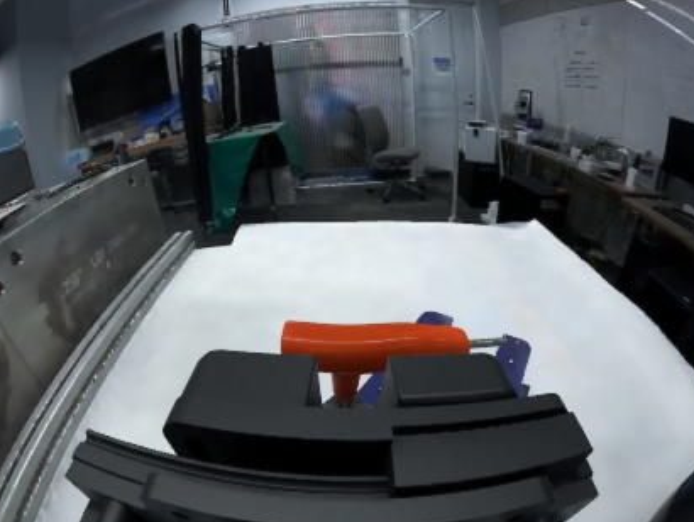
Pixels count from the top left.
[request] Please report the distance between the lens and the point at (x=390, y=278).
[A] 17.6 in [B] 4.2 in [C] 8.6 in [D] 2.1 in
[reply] [A]
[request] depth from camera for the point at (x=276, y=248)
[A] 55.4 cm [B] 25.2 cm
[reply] [A]
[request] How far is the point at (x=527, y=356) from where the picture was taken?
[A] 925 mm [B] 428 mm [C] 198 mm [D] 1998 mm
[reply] [C]
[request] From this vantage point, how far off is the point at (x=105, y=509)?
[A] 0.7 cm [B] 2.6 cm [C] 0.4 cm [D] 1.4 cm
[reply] [B]
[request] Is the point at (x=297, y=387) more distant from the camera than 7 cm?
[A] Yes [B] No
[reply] [B]
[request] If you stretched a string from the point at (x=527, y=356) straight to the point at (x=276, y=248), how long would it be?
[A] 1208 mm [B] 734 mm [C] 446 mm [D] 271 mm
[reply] [C]
